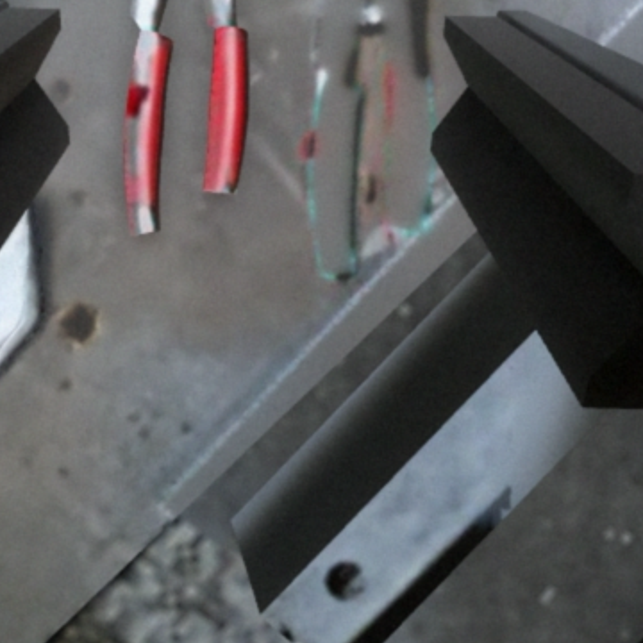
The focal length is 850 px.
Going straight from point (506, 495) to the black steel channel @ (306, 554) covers 73 millimetres.
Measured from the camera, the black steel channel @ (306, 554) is 305 millimetres away.
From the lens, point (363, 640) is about 308 millimetres away.
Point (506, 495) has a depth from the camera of 309 millimetres.
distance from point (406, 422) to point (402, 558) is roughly 48 millimetres
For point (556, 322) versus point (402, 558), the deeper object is point (402, 558).
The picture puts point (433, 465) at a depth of 302 millimetres.
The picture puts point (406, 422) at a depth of 320 millimetres.
